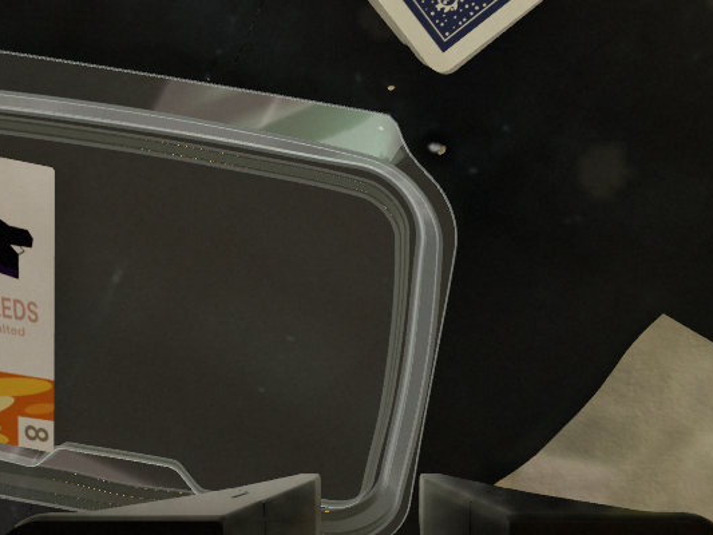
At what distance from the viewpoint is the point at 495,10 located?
18.4cm

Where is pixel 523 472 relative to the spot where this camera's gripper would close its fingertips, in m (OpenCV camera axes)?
(0.043, 0.009, 0.054)

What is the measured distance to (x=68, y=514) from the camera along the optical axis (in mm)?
109

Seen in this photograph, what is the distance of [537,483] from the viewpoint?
23.4 centimetres

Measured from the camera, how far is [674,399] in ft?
0.710

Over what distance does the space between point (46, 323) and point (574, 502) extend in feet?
0.522

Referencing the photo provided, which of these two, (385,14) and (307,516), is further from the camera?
(385,14)

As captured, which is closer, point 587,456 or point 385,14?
point 385,14

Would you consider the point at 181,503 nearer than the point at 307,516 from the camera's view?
Yes

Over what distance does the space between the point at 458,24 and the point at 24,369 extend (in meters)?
0.149

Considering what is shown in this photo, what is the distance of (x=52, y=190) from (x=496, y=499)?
0.461 feet

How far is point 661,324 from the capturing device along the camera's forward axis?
0.676 ft

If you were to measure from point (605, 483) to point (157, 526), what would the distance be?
0.158 m

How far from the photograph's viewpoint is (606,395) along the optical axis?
217 millimetres

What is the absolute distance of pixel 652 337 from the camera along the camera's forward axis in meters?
0.209

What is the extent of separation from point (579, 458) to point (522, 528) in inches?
5.14

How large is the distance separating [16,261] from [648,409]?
167 millimetres

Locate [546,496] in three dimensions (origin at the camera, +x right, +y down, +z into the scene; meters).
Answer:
(0.029, 0.035, 0.128)

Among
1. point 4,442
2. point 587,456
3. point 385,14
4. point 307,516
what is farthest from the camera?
point 4,442

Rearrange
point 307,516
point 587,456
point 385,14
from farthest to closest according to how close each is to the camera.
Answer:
1. point 587,456
2. point 385,14
3. point 307,516

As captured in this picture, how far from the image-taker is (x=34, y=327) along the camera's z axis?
23.1cm

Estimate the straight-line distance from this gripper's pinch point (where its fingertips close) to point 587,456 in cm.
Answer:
7.7

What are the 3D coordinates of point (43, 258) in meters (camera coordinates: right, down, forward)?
(-0.080, -0.002, 0.222)

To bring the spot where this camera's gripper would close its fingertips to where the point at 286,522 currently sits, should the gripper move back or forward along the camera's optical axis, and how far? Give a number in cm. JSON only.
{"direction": "back", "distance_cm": 3.9}

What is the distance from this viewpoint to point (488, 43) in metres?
0.187

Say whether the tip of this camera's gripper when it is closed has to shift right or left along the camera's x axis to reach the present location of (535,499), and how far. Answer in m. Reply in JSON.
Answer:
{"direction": "right", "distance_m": 0.023}

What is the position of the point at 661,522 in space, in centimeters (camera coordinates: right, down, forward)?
(3.8, 3.1, 10.4)
